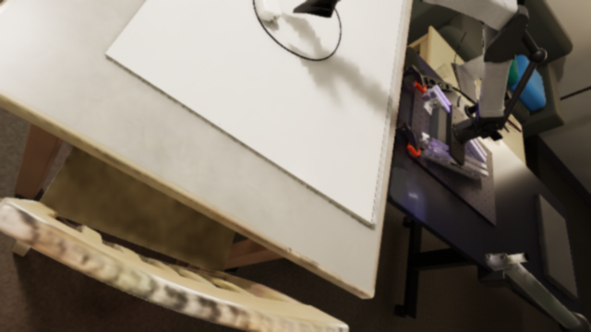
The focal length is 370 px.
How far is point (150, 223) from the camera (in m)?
0.82
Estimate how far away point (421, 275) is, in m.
2.11
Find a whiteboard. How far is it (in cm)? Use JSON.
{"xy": [168, 44], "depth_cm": 62.2}
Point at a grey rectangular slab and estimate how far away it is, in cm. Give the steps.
Location: (552, 267)
Edge pixels: (547, 201), (561, 290)
Apparent size = sqrt((561 - 547)^2 + (290 - 201)^2) = 90 px
Physical size ≈ 35.4 cm
Distance from the camera = focal length * physical size / apparent size = 370 * 35.4 / 90 = 145.5 cm
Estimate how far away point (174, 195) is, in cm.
56.8
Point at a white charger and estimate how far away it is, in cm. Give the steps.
Location: (267, 13)
Edge pixels: (258, 13), (281, 13)
Apparent size = 281 - 258 = 23 px
Physical size ≈ 4.9 cm
Distance from the camera = focal length * physical size / apparent size = 370 * 4.9 / 23 = 78.8 cm
